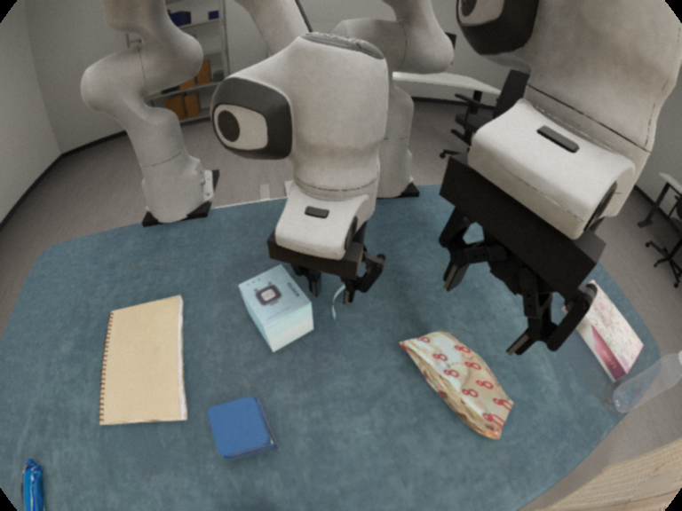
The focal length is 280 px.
The tan notebook located at (152, 332) appears at a camera distance of 37 cm.
The clear plastic bottle located at (635, 387) appears at a camera distance of 24 cm.
The light blue box located at (280, 323) appears at a camera distance of 34 cm.
The spot at pixel (220, 442) appears at a camera distance of 24 cm.
The spot at pixel (479, 419) appears at a camera distance of 28 cm.
The blue block located at (250, 431) appears at a camera distance of 25 cm.
The depth of the spot at pixel (303, 324) exceeds that of the spot at pixel (467, 184) by 25 cm.
The distance from the clear plastic bottle located at (635, 387) to the blue block located at (250, 431) is 58 cm.
